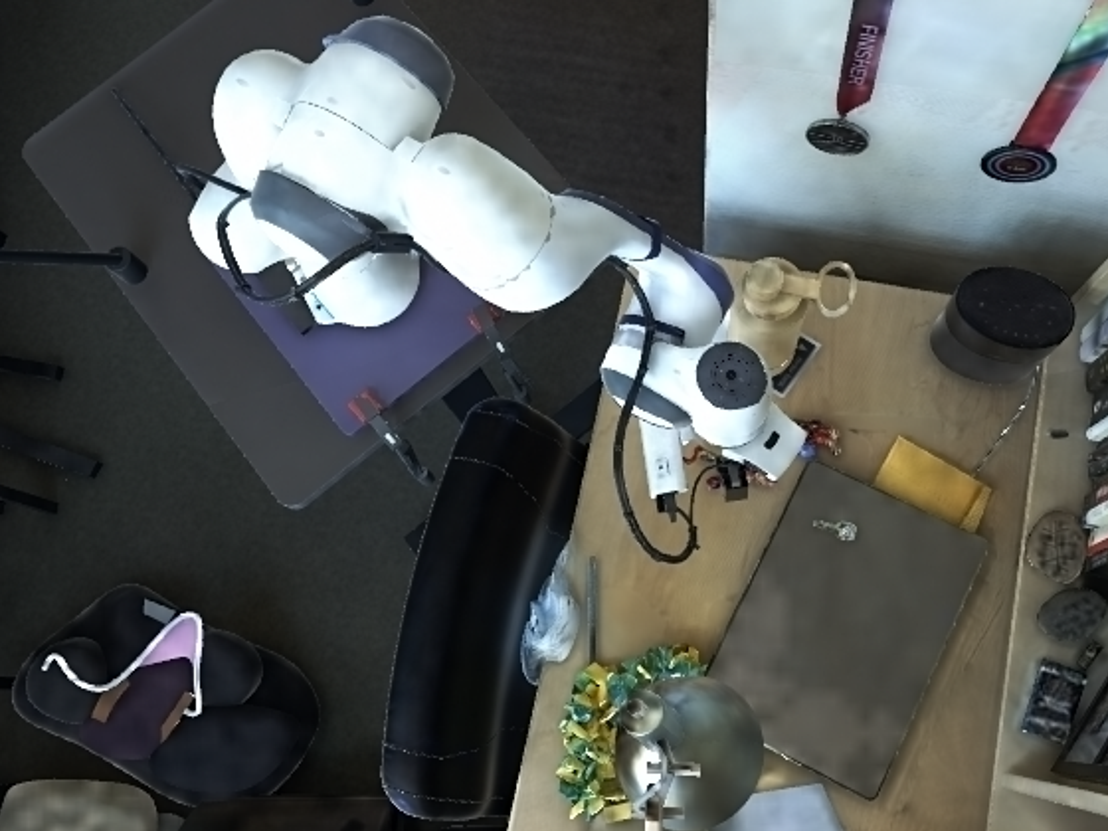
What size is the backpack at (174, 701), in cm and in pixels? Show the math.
Physical size ≈ 55.4 cm
Edges: (48, 637), (298, 764)
Apparent size = √((298 − 48)² + (764 − 637)²) = 280 px
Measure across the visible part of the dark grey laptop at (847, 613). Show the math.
Physical size ≈ 35.6 cm
Edges: (781, 755), (901, 498)
Apparent size = √((901 − 781)² + (755 − 498)²) = 284 px
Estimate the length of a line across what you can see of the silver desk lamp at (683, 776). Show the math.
Physical size ≈ 12.8 cm
Edges: (615, 757), (749, 795)
Apparent size = √((749 − 615)² + (795 − 757)²) = 139 px
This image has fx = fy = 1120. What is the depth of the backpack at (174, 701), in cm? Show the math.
Distance from the camera = focal length × physical size ÷ apparent size = 1120 × 55.4 ÷ 280 = 221.6 cm
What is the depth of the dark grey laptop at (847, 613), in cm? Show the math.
Distance from the camera = focal length × physical size ÷ apparent size = 1120 × 35.6 ÷ 284 = 140.4 cm
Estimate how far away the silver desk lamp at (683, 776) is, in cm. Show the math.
Distance from the camera = focal length × physical size ÷ apparent size = 1120 × 12.8 ÷ 139 = 103.1 cm
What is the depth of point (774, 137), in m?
1.40
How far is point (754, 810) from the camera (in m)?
1.38
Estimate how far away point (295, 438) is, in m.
1.57
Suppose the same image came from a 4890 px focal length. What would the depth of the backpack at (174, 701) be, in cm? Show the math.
Distance from the camera = focal length × physical size ÷ apparent size = 4890 × 55.4 ÷ 280 = 967.5 cm
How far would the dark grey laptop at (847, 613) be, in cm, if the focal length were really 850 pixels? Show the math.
Distance from the camera = focal length × physical size ÷ apparent size = 850 × 35.6 ÷ 284 = 106.5 cm
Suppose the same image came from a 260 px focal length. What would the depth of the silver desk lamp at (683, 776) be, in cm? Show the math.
Distance from the camera = focal length × physical size ÷ apparent size = 260 × 12.8 ÷ 139 = 23.9 cm
